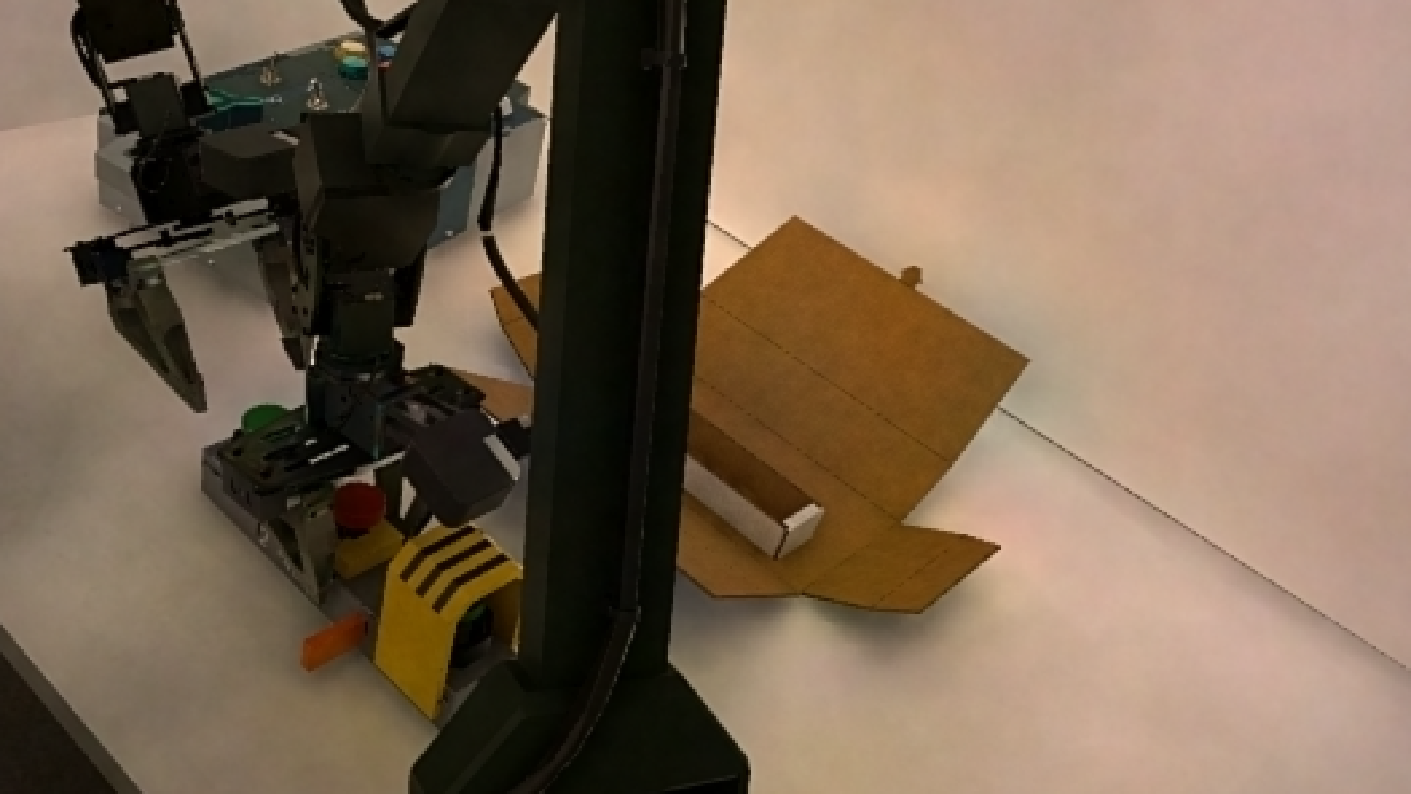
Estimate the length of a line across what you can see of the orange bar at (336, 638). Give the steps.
Physical span ≈ 4.1 cm
Edge pixels: (300, 659), (367, 622)
Span in pixels = √((367 - 300)² + (659 - 622)²) = 77 px
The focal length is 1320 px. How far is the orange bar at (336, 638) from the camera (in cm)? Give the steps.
Depth = focal length × physical span / span in pixels = 1320 × 4.1 / 77 = 70.3 cm
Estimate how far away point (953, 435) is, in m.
0.979
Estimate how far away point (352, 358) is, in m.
0.675
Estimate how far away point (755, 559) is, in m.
0.883
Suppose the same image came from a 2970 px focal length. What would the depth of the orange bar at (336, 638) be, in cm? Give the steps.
Depth = focal length × physical span / span in pixels = 2970 × 4.1 / 77 = 158.1 cm
